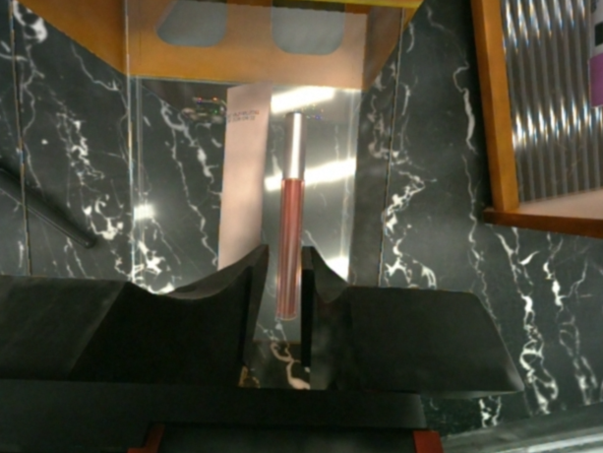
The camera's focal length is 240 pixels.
For this image, determine the depth of the pink cream tube at (x=237, y=245). Answer in cm. 14
What's the z-distance of the spot at (x=413, y=207) from the camera in cm? 24
Depth difference? the spot at (x=413, y=270) vs. the red lip gloss at (x=289, y=258). Answer in cm. 10
What depth would a depth sensor at the camera report for the spot at (x=199, y=344) in cm? 6
Give me the depth of the spot at (x=424, y=169). Answer in cm. 24
From the camera, how far is the spot at (x=16, y=382) in cm? 3
Need depth of the spot at (x=481, y=214) from the camera. Answer in cm. 24
